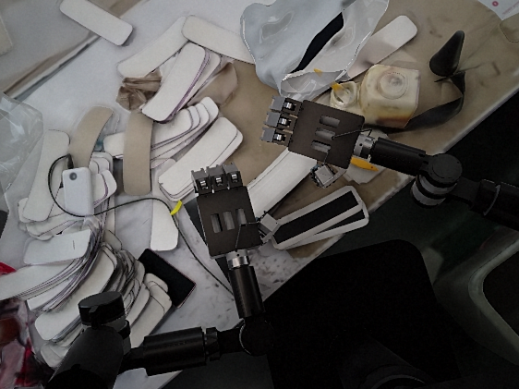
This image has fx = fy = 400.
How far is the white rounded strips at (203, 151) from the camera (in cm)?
104.7
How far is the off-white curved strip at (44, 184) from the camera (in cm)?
107.1
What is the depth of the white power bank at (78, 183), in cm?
100.7
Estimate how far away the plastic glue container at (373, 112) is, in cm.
96.3
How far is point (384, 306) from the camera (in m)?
1.269
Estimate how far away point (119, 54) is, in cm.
114.5
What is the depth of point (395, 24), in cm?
105.7
